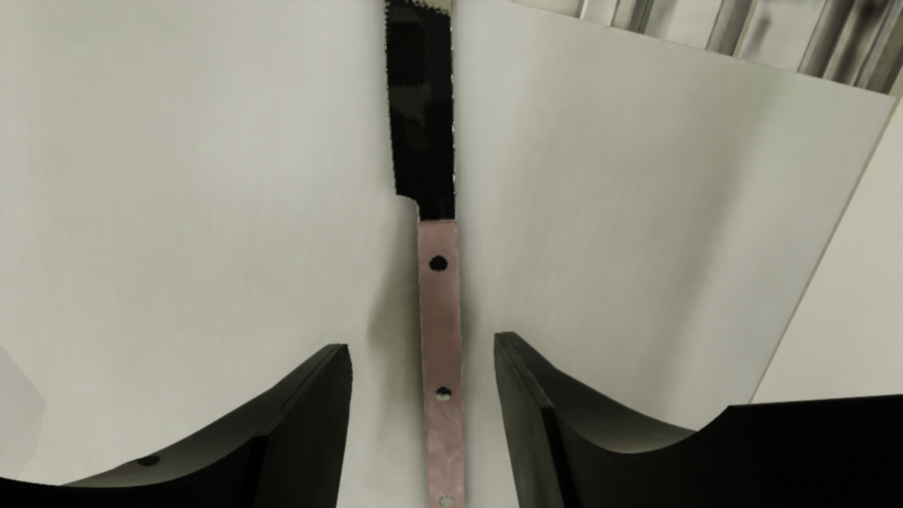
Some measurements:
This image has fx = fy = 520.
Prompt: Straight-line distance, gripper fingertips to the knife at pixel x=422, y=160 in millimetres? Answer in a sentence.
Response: The fingertips are 47 millimetres from the knife.

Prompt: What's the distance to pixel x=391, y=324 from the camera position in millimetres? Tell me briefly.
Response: Roughly 170 millimetres from the viewpoint.

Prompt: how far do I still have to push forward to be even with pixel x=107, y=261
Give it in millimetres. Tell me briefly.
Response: Roughly 33 millimetres.

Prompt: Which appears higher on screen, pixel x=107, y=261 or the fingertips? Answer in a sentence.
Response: Pixel x=107, y=261 is higher in the 2D image.

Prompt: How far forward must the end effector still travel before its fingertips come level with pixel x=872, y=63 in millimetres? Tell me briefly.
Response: Something like 71 millimetres.

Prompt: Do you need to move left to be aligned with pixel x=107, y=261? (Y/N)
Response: Y

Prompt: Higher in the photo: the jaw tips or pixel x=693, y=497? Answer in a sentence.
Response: The jaw tips are higher in the photo.

